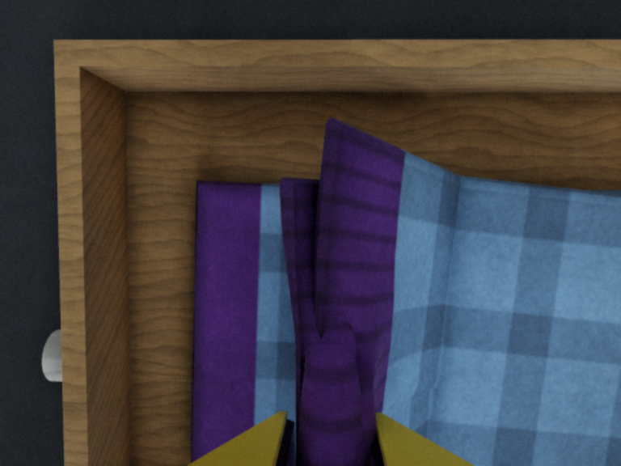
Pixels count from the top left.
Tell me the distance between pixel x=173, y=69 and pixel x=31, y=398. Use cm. 14.5
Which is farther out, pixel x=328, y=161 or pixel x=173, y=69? pixel x=173, y=69
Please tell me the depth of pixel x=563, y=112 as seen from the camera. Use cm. 18.1
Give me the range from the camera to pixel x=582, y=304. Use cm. 16.8
